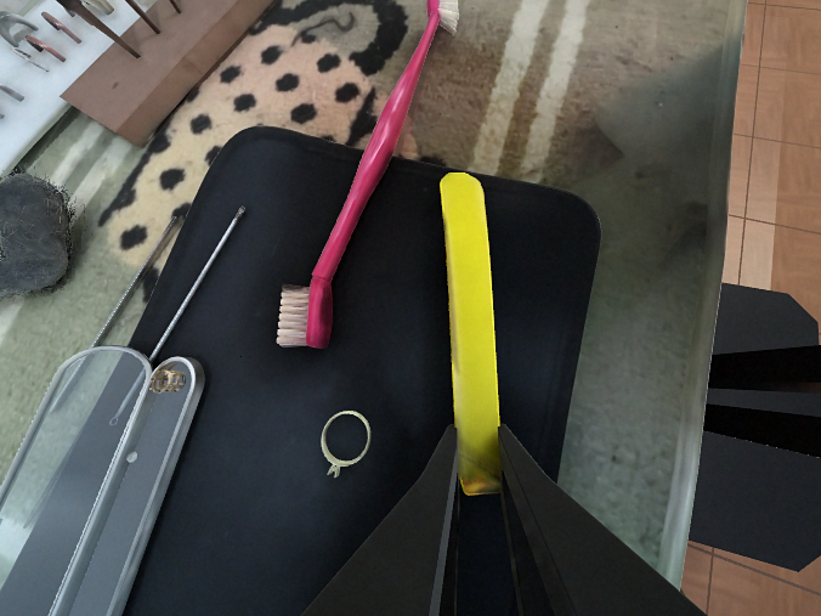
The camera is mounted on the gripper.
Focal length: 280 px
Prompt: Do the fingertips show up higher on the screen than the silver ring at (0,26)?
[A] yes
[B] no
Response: B

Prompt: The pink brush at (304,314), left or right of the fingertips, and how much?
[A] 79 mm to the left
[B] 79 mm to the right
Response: A

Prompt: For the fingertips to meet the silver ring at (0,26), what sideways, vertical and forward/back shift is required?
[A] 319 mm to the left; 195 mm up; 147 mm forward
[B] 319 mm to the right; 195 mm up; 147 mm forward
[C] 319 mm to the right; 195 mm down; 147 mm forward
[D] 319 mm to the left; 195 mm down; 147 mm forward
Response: A

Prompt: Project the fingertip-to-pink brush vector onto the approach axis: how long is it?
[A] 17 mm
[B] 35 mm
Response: B

